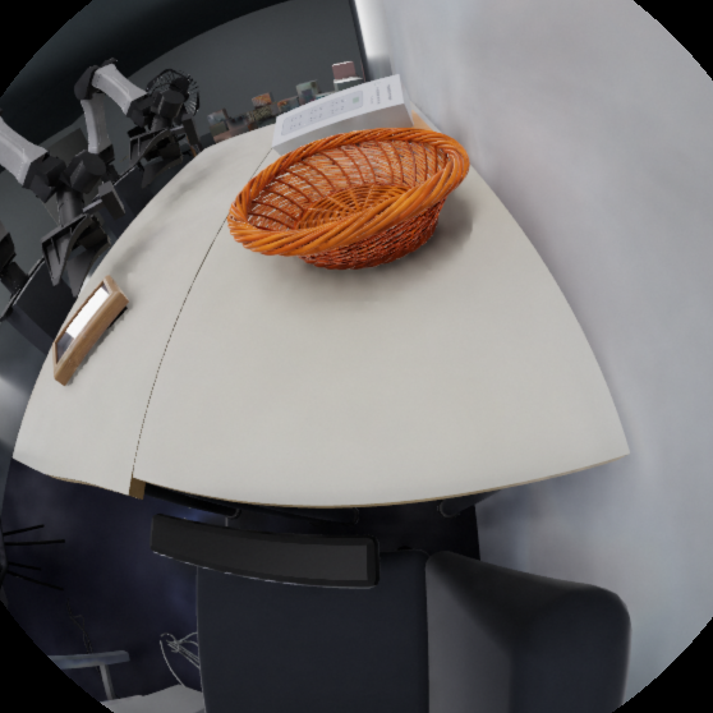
Is the wicker basket at x=358, y=206 more than 600 millimeters from where the picture was taken?
(A) No
(B) Yes
(A) No
Ranking the office chair at x=475, y=628 and pixel x=44, y=446 by distance from the camera, which comes out farther?
(A) pixel x=44, y=446
(B) the office chair at x=475, y=628
(A) pixel x=44, y=446
Compare the depth of pixel x=446, y=90 and pixel x=254, y=283. Which is farther?
(A) pixel x=254, y=283
(B) pixel x=446, y=90
(B) pixel x=446, y=90
How far does pixel x=295, y=368 lie from the point of view of this shot?
(A) 1009 millimeters
(B) 395 millimeters
(C) 247 millimeters
(D) 631 millimeters
(C) 247 millimeters
For this image, determine the depth of pixel x=100, y=513.
(A) 1478 millimeters
(B) 959 millimeters
(C) 622 millimeters
(B) 959 millimeters
Is pixel x=376, y=178 nearer to the point the photo was taken from than pixel x=142, y=226?
(A) No
(B) Yes
(B) Yes
Estimate how far pixel x=446, y=90 lies from the office chair at x=475, y=628 in the physical scene.
(A) 784 millimeters
(B) 2607 millimeters
(C) 1430 millimeters
(D) 430 millimeters
(A) 784 millimeters
